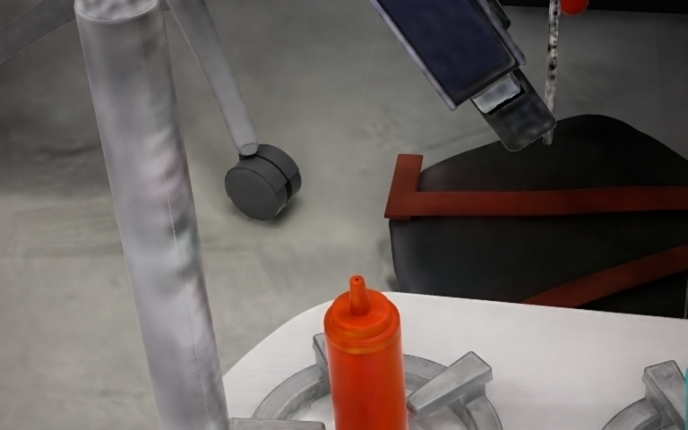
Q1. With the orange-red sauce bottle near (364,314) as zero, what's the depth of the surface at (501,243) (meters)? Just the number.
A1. 0.759

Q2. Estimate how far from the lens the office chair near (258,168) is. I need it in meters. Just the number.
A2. 1.586

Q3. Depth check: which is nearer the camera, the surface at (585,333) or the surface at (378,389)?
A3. surface at (378,389)

